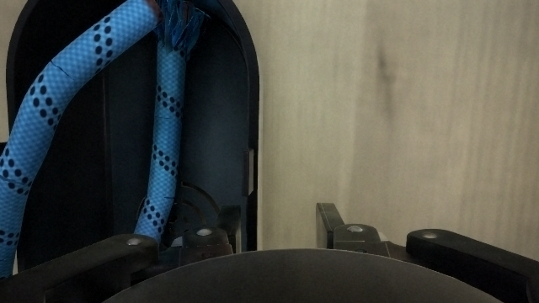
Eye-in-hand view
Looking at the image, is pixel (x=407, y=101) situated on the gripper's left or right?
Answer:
Right.
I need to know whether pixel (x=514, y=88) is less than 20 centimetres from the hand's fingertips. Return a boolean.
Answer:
True
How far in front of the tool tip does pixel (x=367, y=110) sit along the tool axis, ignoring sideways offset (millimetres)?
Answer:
Approximately 48 millimetres.
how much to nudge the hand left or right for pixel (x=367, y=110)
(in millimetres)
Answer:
41 millimetres right.
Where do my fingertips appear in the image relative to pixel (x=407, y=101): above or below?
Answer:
Below.
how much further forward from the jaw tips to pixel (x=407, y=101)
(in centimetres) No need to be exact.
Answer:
Approximately 5 centimetres.
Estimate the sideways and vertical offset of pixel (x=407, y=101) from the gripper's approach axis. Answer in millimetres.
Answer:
59 millimetres right and 47 millimetres up.
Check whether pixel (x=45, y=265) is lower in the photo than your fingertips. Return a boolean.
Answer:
True.
